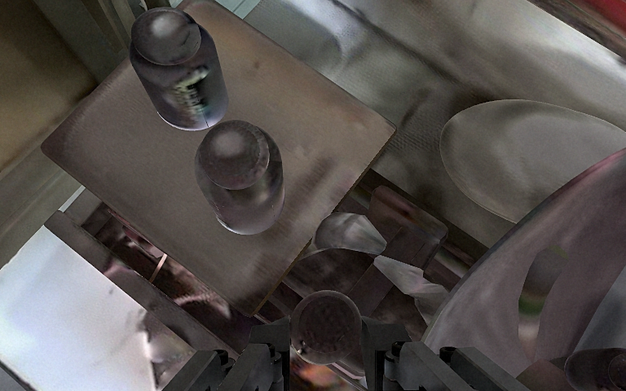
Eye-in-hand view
### Hey, how wide's the small round-topped cylinder near column 324, row 328? Measure in meters. Reply in plain English.
A gripper closing on the small round-topped cylinder near column 324, row 328 needs an opening of about 0.027 metres.

### Could you estimate how far the small round-topped cylinder near column 324, row 328 is from the camera? Measure in meters. Reply in plain English.
From the viewpoint of this photo, the small round-topped cylinder near column 324, row 328 is 0.197 metres away.

